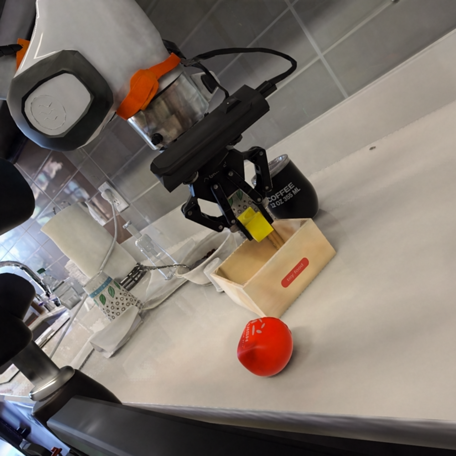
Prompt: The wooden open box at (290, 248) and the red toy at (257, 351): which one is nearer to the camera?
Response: the red toy

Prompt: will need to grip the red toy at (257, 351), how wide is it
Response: about 5 cm

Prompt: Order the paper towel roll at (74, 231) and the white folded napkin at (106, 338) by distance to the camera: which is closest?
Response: the white folded napkin

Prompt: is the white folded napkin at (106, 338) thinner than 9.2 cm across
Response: yes

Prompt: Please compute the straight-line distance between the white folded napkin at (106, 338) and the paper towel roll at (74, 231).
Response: about 47 cm

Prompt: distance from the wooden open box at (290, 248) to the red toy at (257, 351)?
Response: about 15 cm

